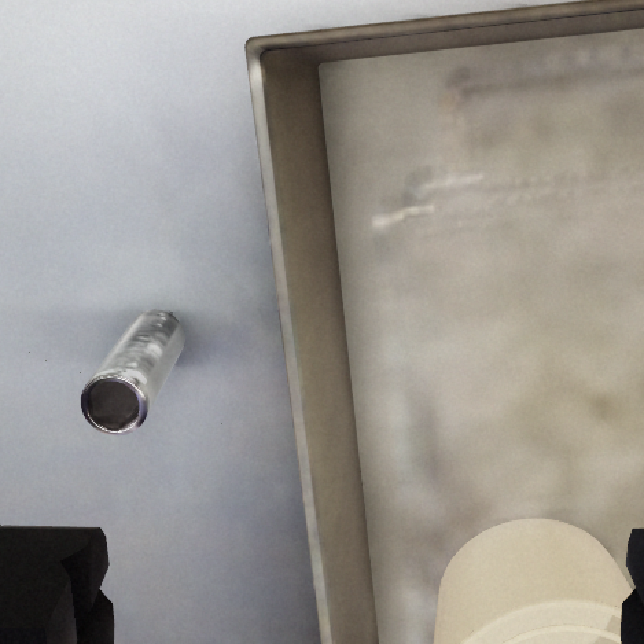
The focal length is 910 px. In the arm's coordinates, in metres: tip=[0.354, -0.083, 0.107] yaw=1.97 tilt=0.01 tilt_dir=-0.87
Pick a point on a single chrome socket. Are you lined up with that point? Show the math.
Single chrome socket: pixel (157, 331)
Spot straight below the gripper: (368, 196)
Gap right in the picture ≈ -0.060 m
Gap up in the picture ≈ -0.037 m
Picture right, in the arm's axes = (cos(yaw), sin(yaw)) = (cos(1.97), sin(1.97)) = (-0.389, 0.921)
Picture up, in the arm's axes = (-sin(yaw), cos(yaw)) = (-0.921, -0.389)
Move = gap right * picture right + gap up * picture up = -0.060 * (-0.389, 0.921) + (-0.037) * (-0.921, -0.389) = (0.057, -0.041) m
New position = tip + move = (0.354, -0.083) + (0.057, -0.041) = (0.411, -0.124) m
Distance to move = sqrt(0.057^2 + (-0.041)^2) = 0.070 m
Lined up (within 0.02 m)? 0.070 >= 0.02, so no
